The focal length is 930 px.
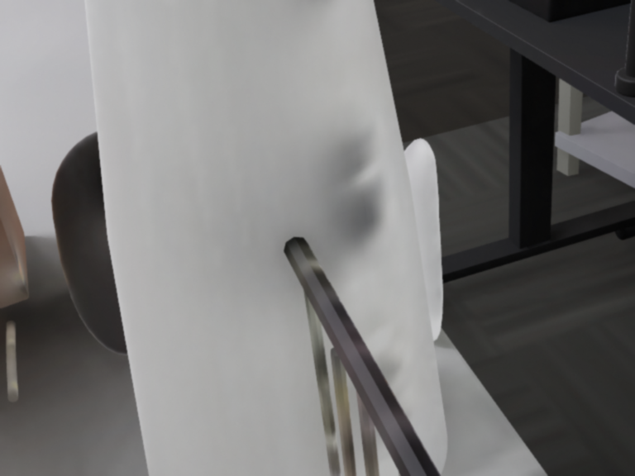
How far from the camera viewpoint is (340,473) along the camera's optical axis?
24.8cm

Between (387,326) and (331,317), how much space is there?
0.185 ft

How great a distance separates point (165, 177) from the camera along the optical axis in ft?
0.675

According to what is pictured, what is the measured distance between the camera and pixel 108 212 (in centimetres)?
23.2

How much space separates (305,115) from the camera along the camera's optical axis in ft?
0.652

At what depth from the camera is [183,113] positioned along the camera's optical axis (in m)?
0.196

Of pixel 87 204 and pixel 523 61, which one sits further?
pixel 523 61

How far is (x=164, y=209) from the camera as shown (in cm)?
21.1

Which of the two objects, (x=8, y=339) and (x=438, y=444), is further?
(x=8, y=339)

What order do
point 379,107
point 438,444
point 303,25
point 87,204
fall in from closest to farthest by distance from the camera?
point 303,25
point 379,107
point 438,444
point 87,204

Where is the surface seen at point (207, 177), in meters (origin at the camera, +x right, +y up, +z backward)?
(-0.024, 0.013, -0.202)

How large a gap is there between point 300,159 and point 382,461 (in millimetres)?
101

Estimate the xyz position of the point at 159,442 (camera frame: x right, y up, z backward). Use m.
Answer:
(-0.046, -0.059, -0.268)

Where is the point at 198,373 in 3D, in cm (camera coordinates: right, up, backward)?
(-3.0, -3.5, -23.6)

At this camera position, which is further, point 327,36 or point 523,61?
point 523,61

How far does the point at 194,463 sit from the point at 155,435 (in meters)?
0.017

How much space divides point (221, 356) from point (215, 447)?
0.034 metres

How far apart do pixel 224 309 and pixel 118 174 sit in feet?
0.132

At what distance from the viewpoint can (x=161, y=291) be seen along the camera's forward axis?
0.738 ft

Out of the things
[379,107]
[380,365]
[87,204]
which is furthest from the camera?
[87,204]

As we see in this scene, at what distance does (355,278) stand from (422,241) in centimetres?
10.3

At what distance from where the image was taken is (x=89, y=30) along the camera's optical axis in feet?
0.676

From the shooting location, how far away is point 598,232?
212.1cm
